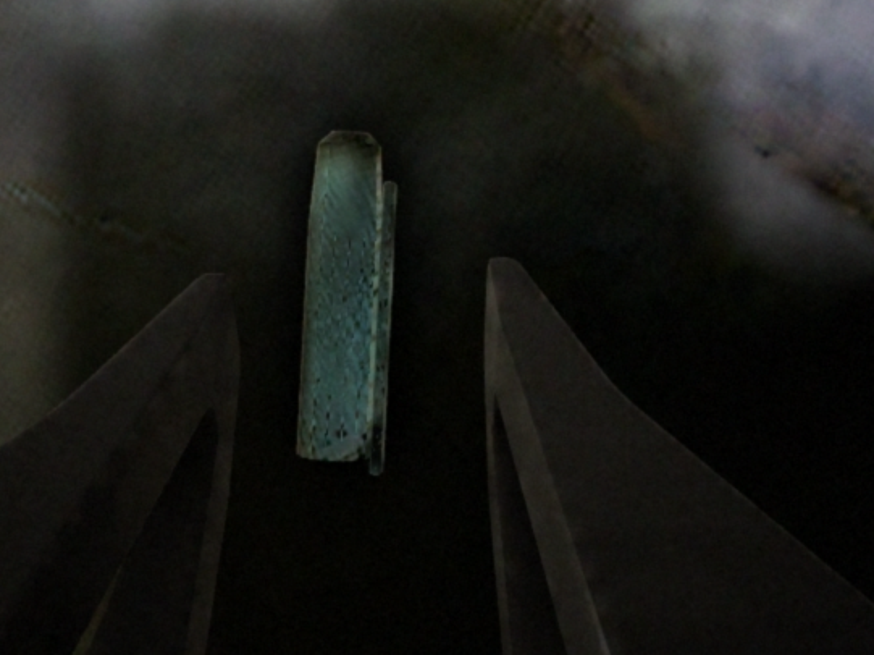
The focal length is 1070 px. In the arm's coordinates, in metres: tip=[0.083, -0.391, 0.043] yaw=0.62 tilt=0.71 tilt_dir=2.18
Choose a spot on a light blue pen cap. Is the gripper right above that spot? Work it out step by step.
Light blue pen cap: at (362, 321)
Where the gripper would land: (371, 298)
Error right in the image: about -0.002 m
Error up in the image: about -0.004 m
Image right, in the arm's axes = (cos(yaw), sin(yaw)) = (cos(0.62), sin(0.62)) = (0.814, 0.581)
Image up, in the arm's axes = (-sin(yaw), cos(yaw)) = (-0.581, 0.814)
Move = error right * image right + error up * image up = -0.002 * (0.814, 0.581) + (-0.004) * (-0.581, 0.814) = (0.001, -0.004) m
Goal = tip + move = (0.083, -0.391) + (0.001, -0.004) = (0.084, -0.395) m
Length of the move = sqrt(0.001^2 + (-0.004)^2) = 0.004 m
Lined up (within 0.02 m)? 0.004 < 0.02, so yes
